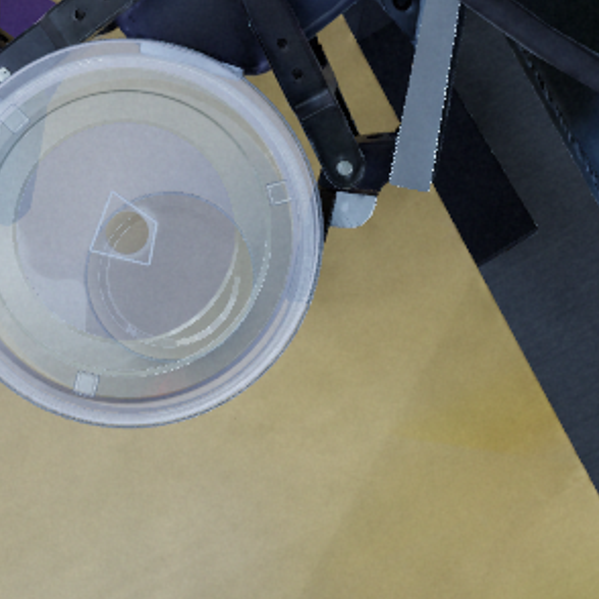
Need the farther of the spot at pixel (357, 119) and the plastic cup near (219, 314) from the camera. Answer in a sentence.
In this photo, of the spot at pixel (357, 119) and the plastic cup near (219, 314), the more distant one is the spot at pixel (357, 119).
Distance from the spot at pixel (355, 390) to the plastic cup near (219, 314)? Answer in a sentence.
The 3D distance between the plastic cup near (219, 314) and the spot at pixel (355, 390) comes to 5.0 inches.
Does the spot at pixel (510, 575) appear deeper in the image than the spot at pixel (17, 60)? Return a boolean.
True
Does the spot at pixel (355, 390) or the spot at pixel (551, 267) sit farther from the camera? Answer in a sentence.
Comparing the spot at pixel (551, 267) and the spot at pixel (355, 390), the more distant object is the spot at pixel (551, 267).
What's the distance to the spot at pixel (306, 587) from the camera position? Answer in a sentence.
Measured from the camera, the spot at pixel (306, 587) is 15.5 inches away.
What distance is the spot at pixel (331, 104) from the camera at? Answer in a sentence.
Measured from the camera, the spot at pixel (331, 104) is 12.2 inches away.
Based on this photo, what's the distance between the spot at pixel (551, 267) and the spot at pixel (306, 587)? Answer in a sentence.
A string stretched from the spot at pixel (551, 267) to the spot at pixel (306, 587) would measure 31.8 inches.
